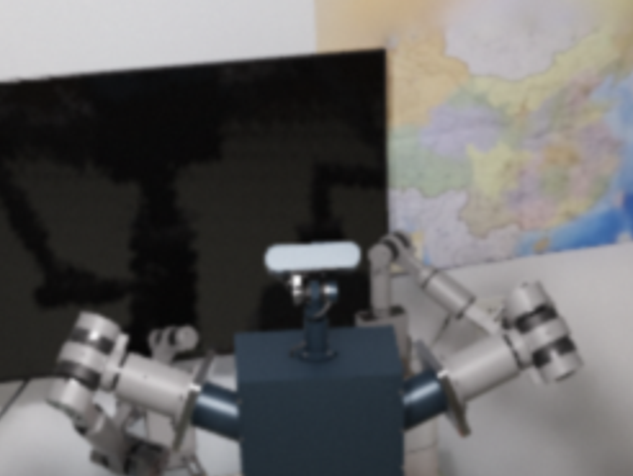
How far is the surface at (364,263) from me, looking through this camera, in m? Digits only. 3.76
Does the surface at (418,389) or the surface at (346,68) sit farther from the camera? surface at (346,68)
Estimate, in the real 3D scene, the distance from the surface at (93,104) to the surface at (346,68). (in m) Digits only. 0.50
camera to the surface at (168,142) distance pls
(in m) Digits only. 3.51
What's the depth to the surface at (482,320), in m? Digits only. 3.47
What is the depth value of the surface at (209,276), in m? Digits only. 3.67
